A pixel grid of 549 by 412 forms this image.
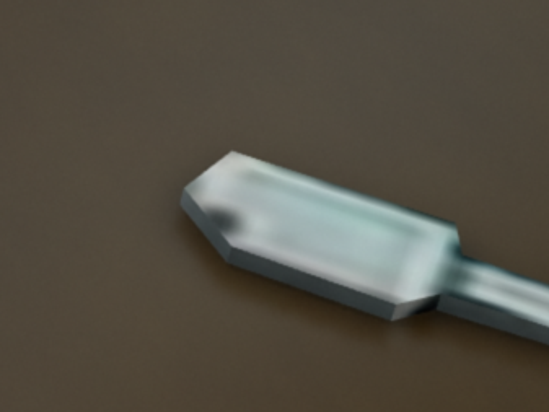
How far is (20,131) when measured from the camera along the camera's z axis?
0.533 m

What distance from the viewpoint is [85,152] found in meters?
0.532

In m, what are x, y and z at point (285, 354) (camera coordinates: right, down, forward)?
(0.002, 0.020, 0.503)

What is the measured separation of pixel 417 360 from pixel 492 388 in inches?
0.43

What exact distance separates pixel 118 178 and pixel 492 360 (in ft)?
0.200

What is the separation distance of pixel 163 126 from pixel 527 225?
5.6 centimetres

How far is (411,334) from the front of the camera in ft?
1.684

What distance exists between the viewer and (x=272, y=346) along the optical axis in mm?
504

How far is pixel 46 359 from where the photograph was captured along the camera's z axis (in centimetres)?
49.0

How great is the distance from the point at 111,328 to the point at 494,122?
91 mm

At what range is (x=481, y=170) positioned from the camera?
0.553 metres

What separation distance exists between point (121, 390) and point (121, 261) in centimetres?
2.9

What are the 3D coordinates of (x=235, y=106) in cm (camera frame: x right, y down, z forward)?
(-0.6, -1.5, 55.1)

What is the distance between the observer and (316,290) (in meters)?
0.514

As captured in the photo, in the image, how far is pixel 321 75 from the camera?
56.4 centimetres

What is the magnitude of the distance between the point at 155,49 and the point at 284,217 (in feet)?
0.159

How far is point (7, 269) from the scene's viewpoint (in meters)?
0.504

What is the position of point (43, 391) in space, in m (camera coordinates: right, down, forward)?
(-0.030, 0.024, 0.484)
